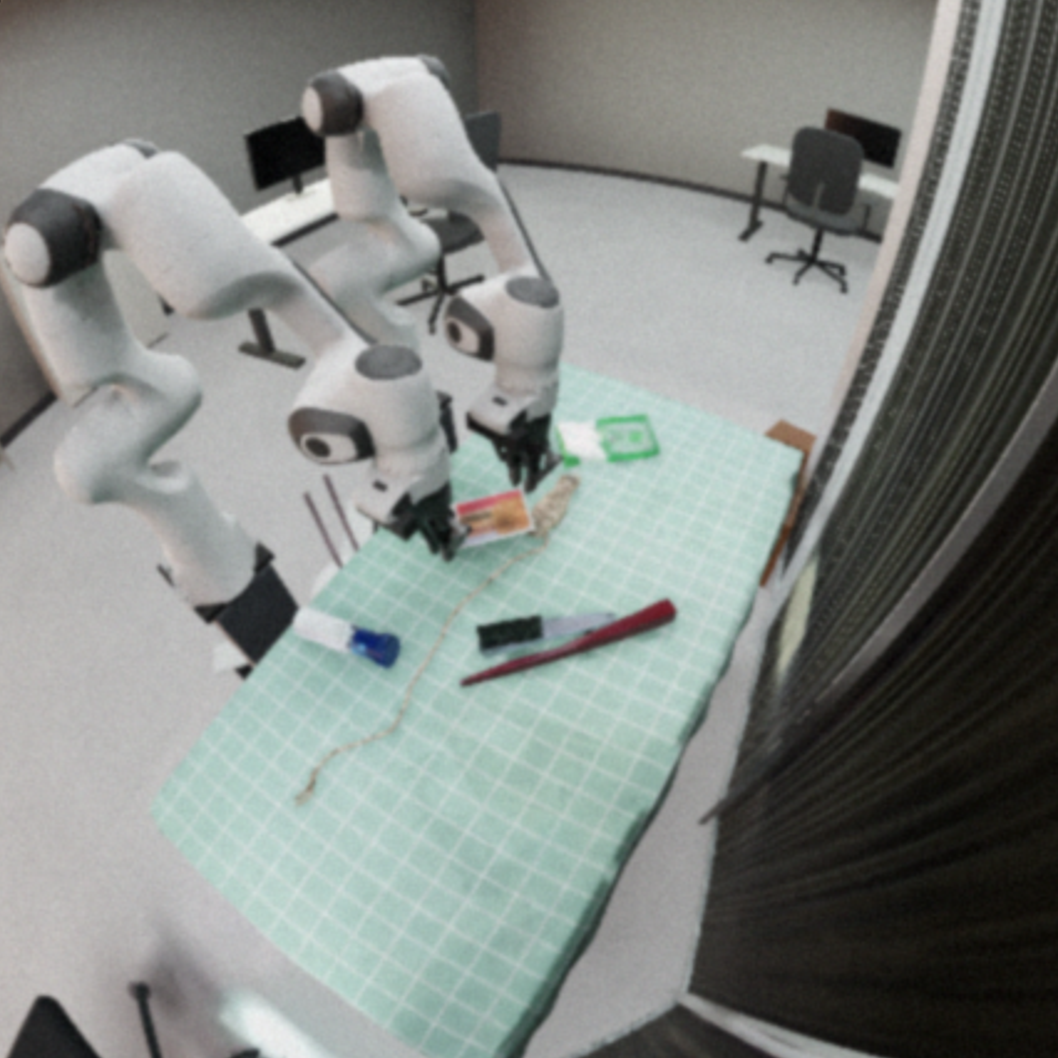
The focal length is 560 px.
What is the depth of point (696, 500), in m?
0.971
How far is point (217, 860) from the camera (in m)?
0.543
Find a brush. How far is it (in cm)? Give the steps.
Pixel: (495, 644)
Opposite edges: (479, 642), (597, 613)
Span in the image = √((597 − 479)² + (642 − 613)²) = 122 px
Physical span ≈ 17.5 cm
Depth = focal length × physical span ÷ span in the image = 560 × 17.5 ÷ 122 = 80.3 cm
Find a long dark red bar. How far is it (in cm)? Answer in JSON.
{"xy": [612, 632], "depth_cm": 77.0}
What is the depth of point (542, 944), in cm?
52.3
